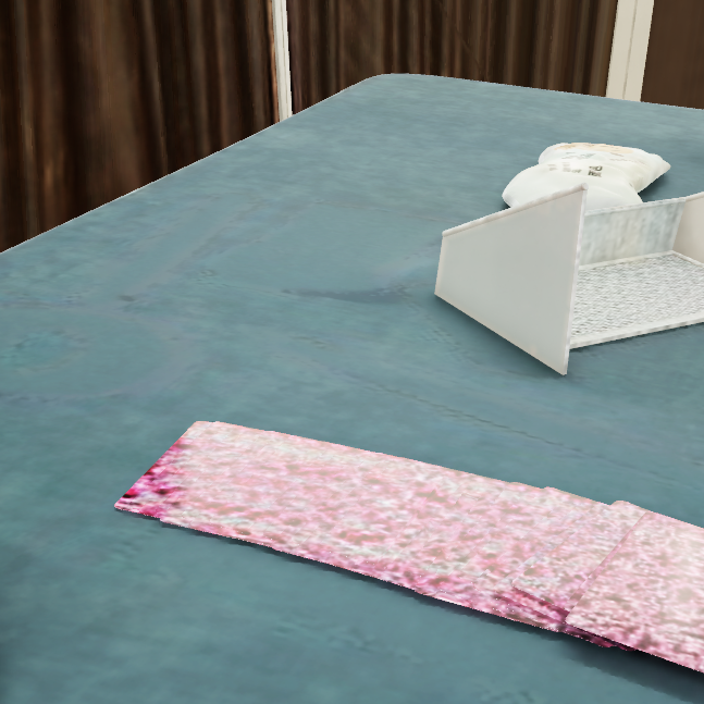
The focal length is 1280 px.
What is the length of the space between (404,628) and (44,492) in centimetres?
16.8

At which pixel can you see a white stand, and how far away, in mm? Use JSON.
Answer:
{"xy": [675, 249], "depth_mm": 850}

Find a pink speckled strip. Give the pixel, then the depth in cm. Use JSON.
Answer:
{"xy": [341, 510], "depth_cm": 51.8}

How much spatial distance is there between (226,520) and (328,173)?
53.5 centimetres

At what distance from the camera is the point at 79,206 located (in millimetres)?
1341

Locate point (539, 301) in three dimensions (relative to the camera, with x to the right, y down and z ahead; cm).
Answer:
(9.8, -2.6, 66.8)

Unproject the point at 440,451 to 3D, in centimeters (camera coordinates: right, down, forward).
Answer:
(4.0, 4.5, 57.7)

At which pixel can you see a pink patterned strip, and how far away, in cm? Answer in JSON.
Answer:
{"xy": [467, 568], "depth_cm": 48.2}

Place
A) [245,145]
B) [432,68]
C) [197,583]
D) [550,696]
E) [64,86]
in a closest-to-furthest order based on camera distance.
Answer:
[550,696] < [197,583] < [245,145] < [64,86] < [432,68]

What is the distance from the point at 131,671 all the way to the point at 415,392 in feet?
0.83

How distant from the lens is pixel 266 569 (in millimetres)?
481

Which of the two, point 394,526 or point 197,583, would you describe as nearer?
point 197,583

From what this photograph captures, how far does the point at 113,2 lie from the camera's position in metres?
1.28

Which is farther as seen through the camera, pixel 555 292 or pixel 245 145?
pixel 245 145

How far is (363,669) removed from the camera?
427 millimetres

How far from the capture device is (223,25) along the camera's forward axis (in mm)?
1307

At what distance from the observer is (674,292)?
2.557 ft

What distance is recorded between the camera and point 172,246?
0.82 meters

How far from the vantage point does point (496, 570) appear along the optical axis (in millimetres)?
481

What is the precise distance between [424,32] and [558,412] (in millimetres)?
972
